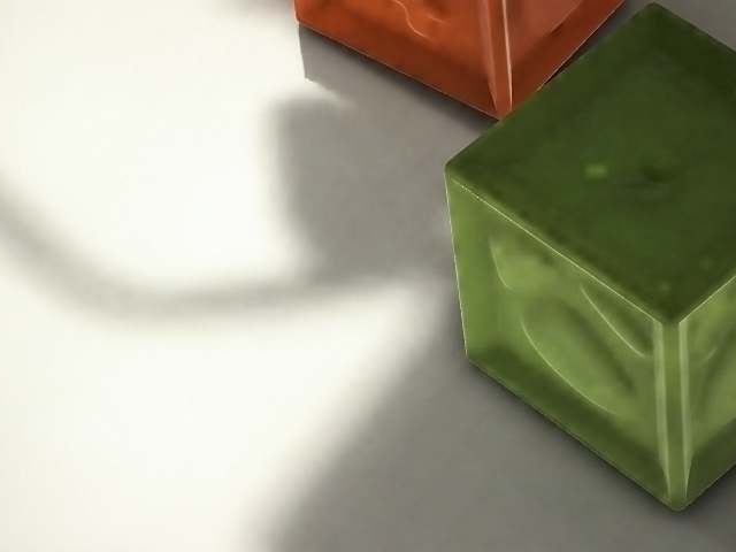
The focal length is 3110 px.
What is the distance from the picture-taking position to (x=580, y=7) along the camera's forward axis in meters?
0.619

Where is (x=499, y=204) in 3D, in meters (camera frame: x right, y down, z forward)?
(0.022, -0.012, 0.526)

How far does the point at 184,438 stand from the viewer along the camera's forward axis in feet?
1.862

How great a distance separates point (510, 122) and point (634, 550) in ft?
0.254

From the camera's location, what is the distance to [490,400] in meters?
0.566

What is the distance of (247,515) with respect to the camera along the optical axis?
0.555 meters

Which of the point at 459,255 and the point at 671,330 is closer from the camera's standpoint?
the point at 671,330

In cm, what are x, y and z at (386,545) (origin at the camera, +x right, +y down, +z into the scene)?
(0.3, 4.7, 54.8)

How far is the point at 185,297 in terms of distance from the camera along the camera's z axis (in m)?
0.589

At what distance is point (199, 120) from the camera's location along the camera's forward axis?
0.619 metres

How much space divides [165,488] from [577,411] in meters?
0.076

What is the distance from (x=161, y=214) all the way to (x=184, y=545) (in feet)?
0.261

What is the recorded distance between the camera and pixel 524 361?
22.10 inches

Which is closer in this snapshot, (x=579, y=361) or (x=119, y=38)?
(x=579, y=361)

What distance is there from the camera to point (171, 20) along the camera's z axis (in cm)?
63.8

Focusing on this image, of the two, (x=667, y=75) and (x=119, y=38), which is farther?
(x=119, y=38)

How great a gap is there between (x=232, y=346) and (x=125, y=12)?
0.094m

